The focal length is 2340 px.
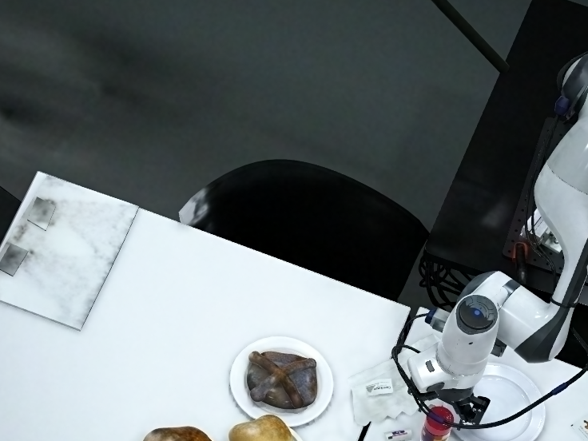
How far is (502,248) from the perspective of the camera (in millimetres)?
4461

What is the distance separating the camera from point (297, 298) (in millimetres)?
4354

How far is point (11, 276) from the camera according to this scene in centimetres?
429.8

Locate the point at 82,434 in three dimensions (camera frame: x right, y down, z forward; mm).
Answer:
(-374, 379, 4140)

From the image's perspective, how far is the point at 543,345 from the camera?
3862mm

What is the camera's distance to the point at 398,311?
14.319 feet

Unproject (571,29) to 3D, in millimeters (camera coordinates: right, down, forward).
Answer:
(568, -390, 4779)

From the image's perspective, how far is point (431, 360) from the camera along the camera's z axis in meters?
3.933

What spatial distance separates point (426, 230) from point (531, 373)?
0.342 metres

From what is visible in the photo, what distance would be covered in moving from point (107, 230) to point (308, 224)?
43.7cm

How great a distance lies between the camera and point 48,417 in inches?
163.42

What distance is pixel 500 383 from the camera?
4.299m

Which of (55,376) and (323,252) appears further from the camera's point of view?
(323,252)

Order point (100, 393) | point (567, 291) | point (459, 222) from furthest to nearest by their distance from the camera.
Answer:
1. point (459, 222)
2. point (100, 393)
3. point (567, 291)

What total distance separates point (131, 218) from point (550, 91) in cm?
90.5

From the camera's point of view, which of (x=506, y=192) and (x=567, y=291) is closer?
(x=567, y=291)

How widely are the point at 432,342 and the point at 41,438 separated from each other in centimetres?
74.6
